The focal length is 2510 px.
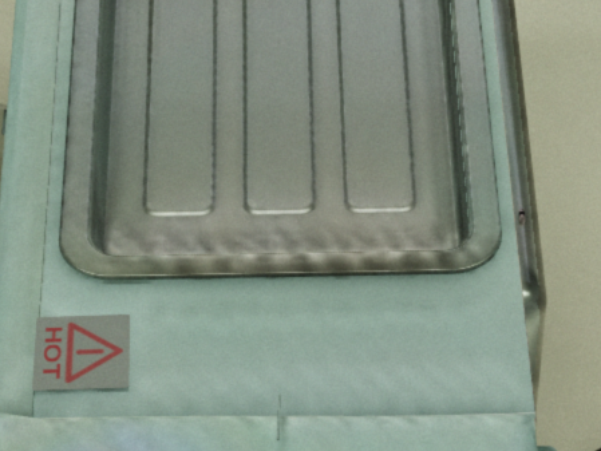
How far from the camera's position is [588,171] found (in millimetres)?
1161

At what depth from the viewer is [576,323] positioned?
1098 mm

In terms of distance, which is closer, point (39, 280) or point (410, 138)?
point (39, 280)

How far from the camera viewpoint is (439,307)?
832 mm

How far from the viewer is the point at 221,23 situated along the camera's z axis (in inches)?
36.96

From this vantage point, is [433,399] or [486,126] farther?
[486,126]

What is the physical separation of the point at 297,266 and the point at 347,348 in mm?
37

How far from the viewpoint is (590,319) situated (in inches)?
43.29

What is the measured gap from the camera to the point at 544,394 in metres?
1.070

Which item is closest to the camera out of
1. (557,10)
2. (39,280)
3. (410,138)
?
(39,280)

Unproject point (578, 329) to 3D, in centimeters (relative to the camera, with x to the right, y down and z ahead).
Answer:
(12.1, 4.6, 109.5)

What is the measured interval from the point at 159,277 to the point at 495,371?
11.7 centimetres

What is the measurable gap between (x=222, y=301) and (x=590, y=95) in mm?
406

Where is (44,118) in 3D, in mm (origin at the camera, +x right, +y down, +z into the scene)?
(-91, -38, 894)

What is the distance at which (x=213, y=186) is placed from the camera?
88.1cm

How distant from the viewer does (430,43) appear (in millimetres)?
931
